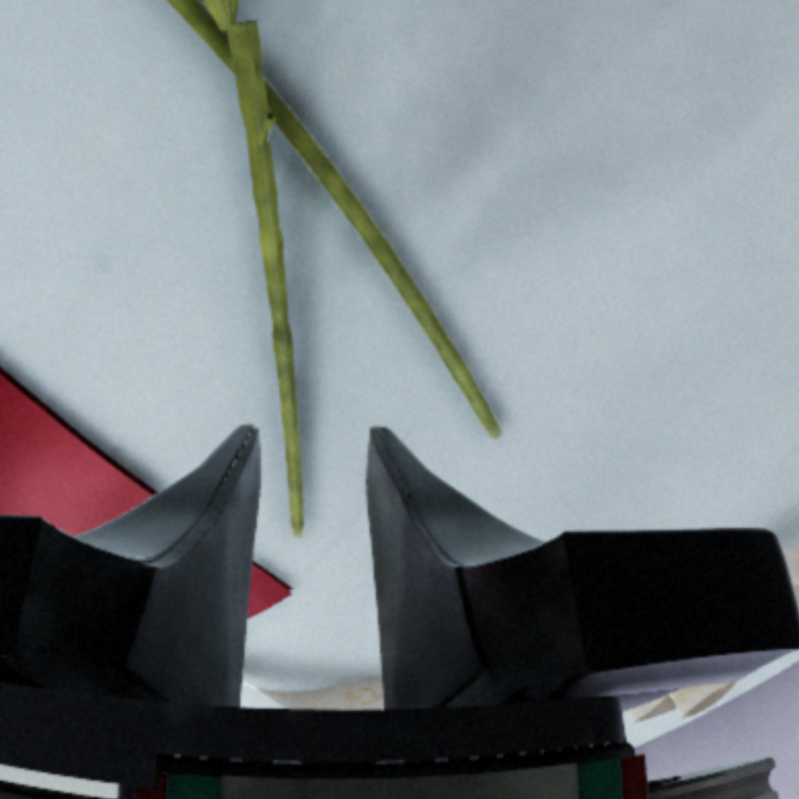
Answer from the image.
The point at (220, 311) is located 0.05 m from the end effector's fingertips.
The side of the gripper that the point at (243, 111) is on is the left.
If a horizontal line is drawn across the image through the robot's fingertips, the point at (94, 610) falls below it.
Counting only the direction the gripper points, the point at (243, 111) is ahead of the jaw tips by 0.04 m.
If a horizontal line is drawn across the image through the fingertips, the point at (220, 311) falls above it.
